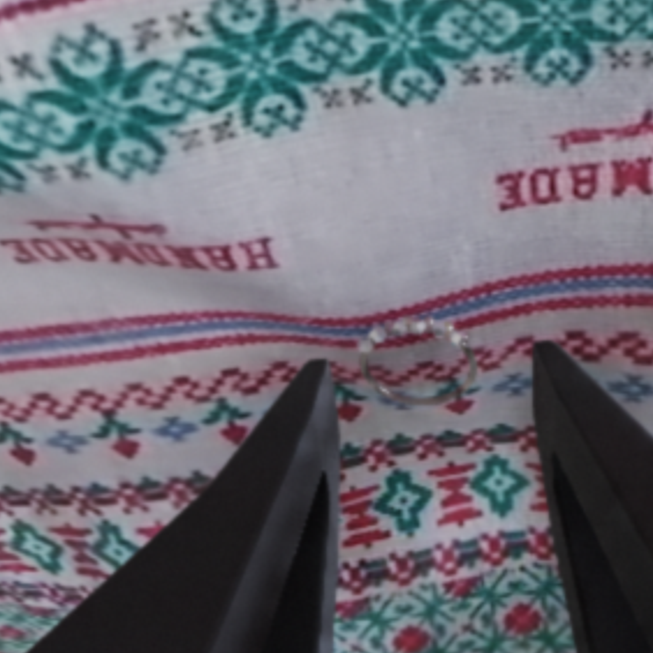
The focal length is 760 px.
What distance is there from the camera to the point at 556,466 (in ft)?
0.33

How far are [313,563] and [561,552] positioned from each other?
0.101ft

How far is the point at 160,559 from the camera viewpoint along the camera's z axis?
0.229 ft

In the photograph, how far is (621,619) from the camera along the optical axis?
0.300 ft

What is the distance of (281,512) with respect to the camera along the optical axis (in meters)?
0.08

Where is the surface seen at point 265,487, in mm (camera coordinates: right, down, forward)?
(-5, 14, 78)

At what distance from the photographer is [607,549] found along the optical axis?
0.246ft

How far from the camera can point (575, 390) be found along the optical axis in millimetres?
89

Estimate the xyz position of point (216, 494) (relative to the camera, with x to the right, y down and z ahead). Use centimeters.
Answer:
(-0.9, 1.5, 7.8)

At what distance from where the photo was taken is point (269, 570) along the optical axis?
0.245 ft

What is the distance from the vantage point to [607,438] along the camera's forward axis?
7.7 cm

